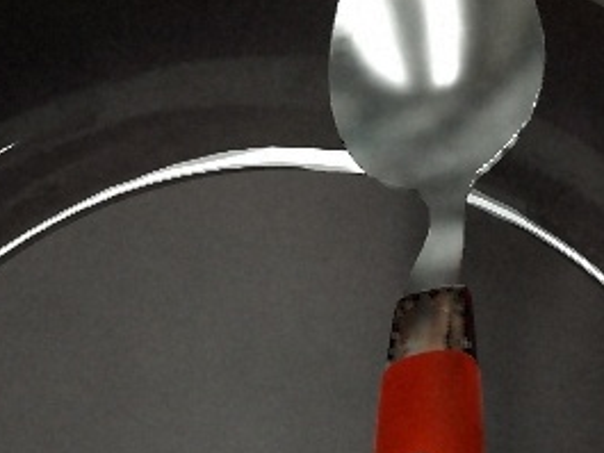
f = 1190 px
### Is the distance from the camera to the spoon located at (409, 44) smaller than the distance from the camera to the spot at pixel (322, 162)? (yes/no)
yes

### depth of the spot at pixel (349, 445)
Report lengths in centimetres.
Maybe 28.5 cm.

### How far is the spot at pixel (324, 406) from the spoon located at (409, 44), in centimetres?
approx 10.1 cm

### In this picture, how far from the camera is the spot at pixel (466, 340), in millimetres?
About 167 mm.

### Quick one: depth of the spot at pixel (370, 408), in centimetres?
It's roughly 28.8 cm from the lens.

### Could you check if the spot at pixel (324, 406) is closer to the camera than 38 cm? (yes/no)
yes

